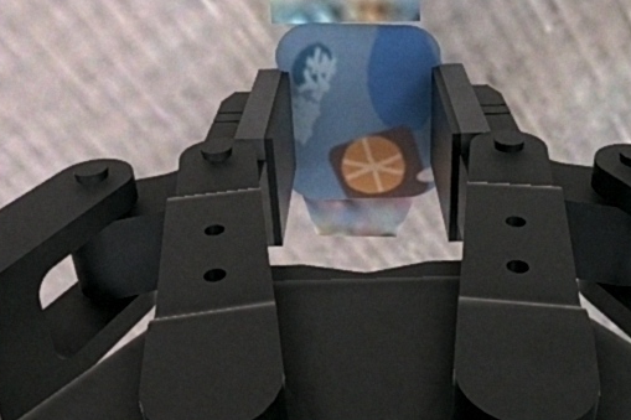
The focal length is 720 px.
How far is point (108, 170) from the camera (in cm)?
10.9
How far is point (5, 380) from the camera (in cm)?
9.1
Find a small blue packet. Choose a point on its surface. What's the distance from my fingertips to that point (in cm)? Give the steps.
Where the fingertips would meet: pixel (362, 119), depth ≈ 15.3 cm
Small blue packet: pixel (381, 112), depth ≈ 15.2 cm
Ahead = object depth - fingertip depth = 15.2 - 15.3 = -0.1 cm
Right of the fingertips ≈ 0.4 cm
Down from the fingertips ≈ -0.2 cm
Straight-line distance = √(ahead² + right² + down²) = √((-0.1)² + 0.4² + (-0.2)²) = 0.5 cm
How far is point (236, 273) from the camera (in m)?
0.078
